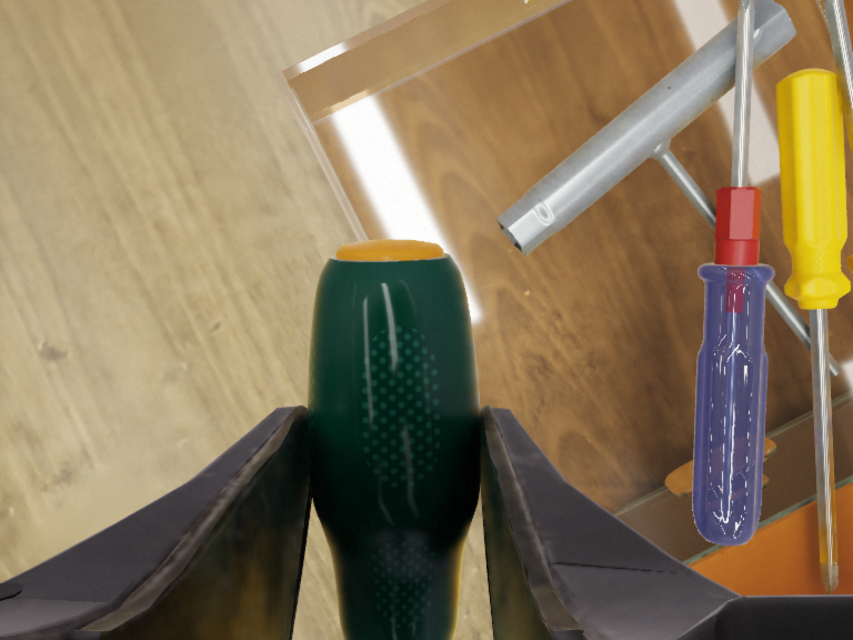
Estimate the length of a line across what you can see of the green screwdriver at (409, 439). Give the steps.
Real span ≈ 2.6 cm
Opposite edges: (307, 439), (480, 439)
Apparent span = 480 - 307 = 173 px
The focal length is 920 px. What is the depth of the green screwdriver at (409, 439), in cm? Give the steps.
Depth = focal length × real span / apparent span = 920 × 2.6 / 173 = 13.8 cm
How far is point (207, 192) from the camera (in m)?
0.35
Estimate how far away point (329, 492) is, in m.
0.13
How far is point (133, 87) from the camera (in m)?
0.35
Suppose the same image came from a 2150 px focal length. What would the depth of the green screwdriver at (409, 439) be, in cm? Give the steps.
Depth = focal length × real span / apparent span = 2150 × 2.6 / 173 = 32.3 cm
